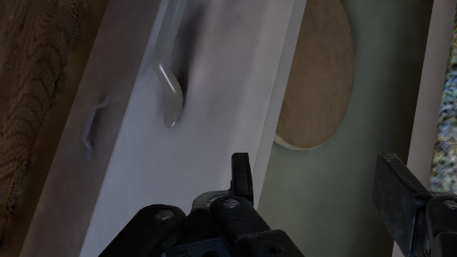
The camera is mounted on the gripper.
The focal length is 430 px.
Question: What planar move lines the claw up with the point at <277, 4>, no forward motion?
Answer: Correction is 0.6 centimetres to the left and 5.7 centimetres up.

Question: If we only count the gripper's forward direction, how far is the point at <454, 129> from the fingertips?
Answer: Estimated 18.5 centimetres.

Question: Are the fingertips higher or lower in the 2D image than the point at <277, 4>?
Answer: The fingertips are lower in the 2D image.

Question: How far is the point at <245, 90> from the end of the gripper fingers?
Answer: I'd put it at 7.7 centimetres.

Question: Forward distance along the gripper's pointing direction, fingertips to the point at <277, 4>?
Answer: 9.8 centimetres forward.

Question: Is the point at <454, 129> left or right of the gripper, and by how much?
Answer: Best guess: 15.5 centimetres to the right.

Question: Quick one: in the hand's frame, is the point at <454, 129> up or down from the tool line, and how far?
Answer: The up/down offset of the point at <454, 129> from the tool axis, in the gripper's frame, is 5.0 centimetres down.

